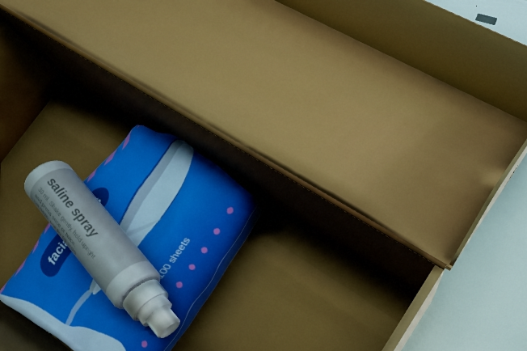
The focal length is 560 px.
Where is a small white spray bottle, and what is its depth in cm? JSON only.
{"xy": [112, 275], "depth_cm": 27.9}
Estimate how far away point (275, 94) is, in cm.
29.5
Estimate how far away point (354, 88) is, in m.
0.317
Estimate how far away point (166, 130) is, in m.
0.331
